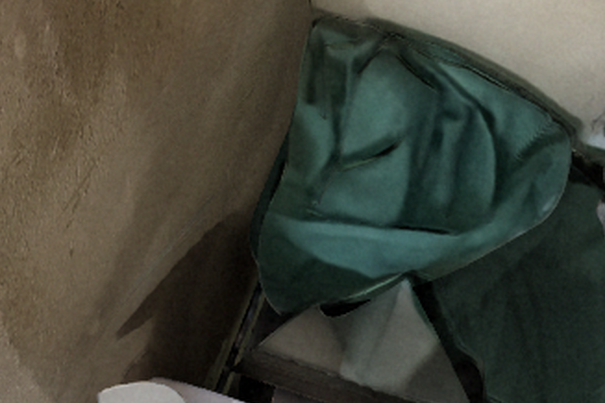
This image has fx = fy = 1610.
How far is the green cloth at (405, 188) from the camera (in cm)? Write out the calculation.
True span: about 22.2 cm
Edges: (286, 160), (542, 222)
Span in the image = sqrt((542 - 286)^2 + (222 - 160)^2) = 263 px
Depth = focal length * true span / span in the image = 1610 * 22.2 / 263 = 135.9 cm
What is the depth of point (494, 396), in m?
1.325
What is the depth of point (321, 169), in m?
1.299
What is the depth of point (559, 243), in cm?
136.1
